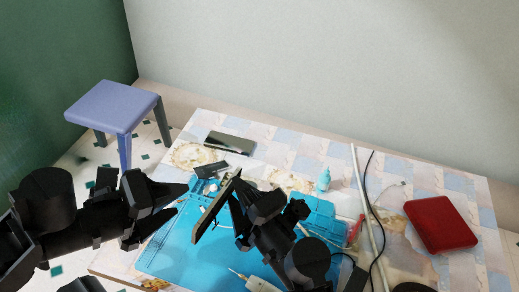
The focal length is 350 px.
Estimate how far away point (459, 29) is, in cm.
167.5
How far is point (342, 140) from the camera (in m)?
2.303
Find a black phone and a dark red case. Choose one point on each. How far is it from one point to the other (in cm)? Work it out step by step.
Black phone: pixel (240, 149), depth ≈ 105.9 cm
Dark red case: pixel (426, 213), depth ≈ 90.3 cm
Gap in the image plane ≈ 51.9 cm
Depth gap = 105.9 - 90.3 = 15.6 cm
Total distance = sqrt(gap in the image plane^2 + depth gap^2) = sqrt(51.9^2 + 15.6^2) = 54.2 cm
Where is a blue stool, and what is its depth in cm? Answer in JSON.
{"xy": [110, 104], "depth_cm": 170.2}
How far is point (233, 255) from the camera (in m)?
0.822
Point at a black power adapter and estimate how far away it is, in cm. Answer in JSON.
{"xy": [361, 278], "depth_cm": 76.6}
